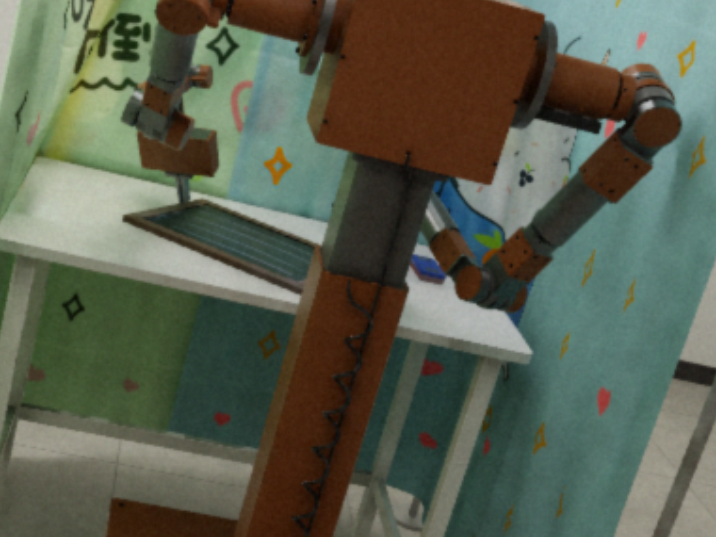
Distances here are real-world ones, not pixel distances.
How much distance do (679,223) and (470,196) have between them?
0.92m

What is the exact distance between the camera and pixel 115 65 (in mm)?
2550

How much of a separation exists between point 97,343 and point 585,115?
1.37 metres

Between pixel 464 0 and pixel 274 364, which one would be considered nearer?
pixel 464 0

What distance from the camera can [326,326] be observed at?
1.82 meters

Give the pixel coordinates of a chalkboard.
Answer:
(270, 255)

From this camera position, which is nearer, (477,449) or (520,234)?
(520,234)

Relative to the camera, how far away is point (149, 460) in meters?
2.98

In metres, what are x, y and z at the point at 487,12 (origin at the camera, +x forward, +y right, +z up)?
(1.677, 0.181, 0.361)

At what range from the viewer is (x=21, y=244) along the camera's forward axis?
2.01m

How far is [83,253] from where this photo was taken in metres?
2.05

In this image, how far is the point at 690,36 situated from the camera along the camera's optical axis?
1966 mm

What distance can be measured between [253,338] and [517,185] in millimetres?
706

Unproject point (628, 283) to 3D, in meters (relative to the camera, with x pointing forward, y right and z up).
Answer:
(1.985, 0.448, -0.025)

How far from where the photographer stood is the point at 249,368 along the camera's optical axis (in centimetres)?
279.8

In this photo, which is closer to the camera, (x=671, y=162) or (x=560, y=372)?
(x=671, y=162)

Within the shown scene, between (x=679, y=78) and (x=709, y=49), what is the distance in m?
0.10

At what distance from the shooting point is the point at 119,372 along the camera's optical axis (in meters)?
2.76
